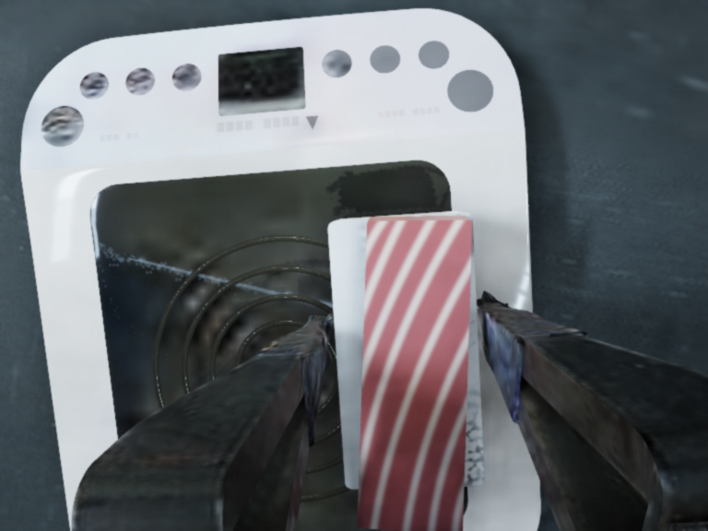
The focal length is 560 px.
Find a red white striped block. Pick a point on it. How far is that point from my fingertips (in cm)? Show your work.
Where the fingertips would meet: at (404, 321), depth ≈ 15.1 cm
Red white striped block: at (426, 392), depth ≈ 13.1 cm
Ahead = object depth - fingertip depth = 13.1 - 15.1 = -2.0 cm
Right of the fingertips ≈ 0.3 cm
Down from the fingertips ≈ 1.4 cm
Total distance = √(ahead² + right² + down²) = √((-2.0)² + 0.3² + 1.4²) = 2.5 cm
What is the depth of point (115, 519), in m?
0.07
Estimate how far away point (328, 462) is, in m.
0.18
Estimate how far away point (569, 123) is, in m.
0.20
